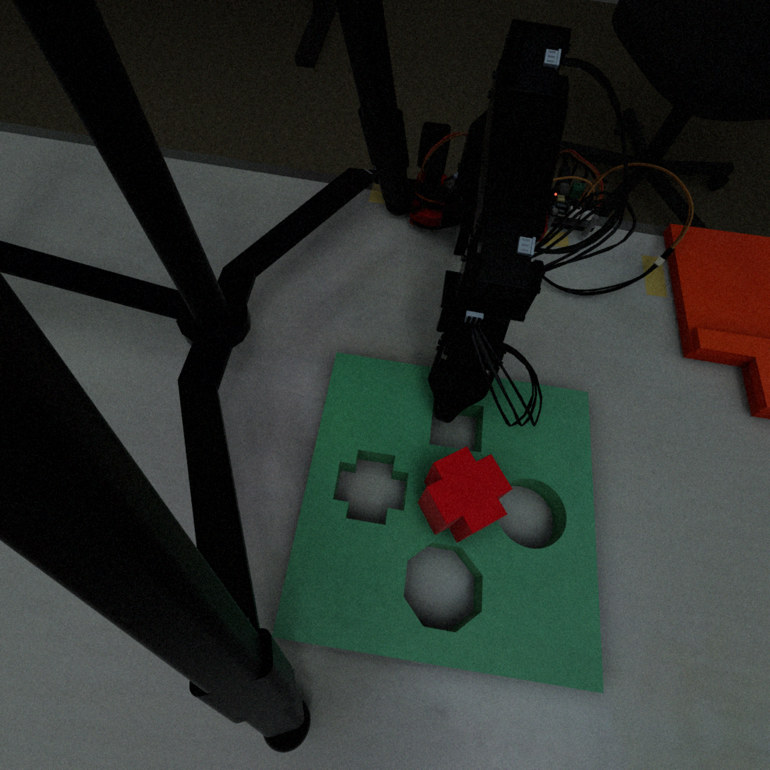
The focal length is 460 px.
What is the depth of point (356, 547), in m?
0.257
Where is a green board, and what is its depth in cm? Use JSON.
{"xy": [333, 591], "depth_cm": 24.7}
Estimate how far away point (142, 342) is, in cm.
33.1
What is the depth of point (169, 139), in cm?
147.5
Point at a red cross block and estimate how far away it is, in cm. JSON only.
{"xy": [477, 486], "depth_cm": 23.2}
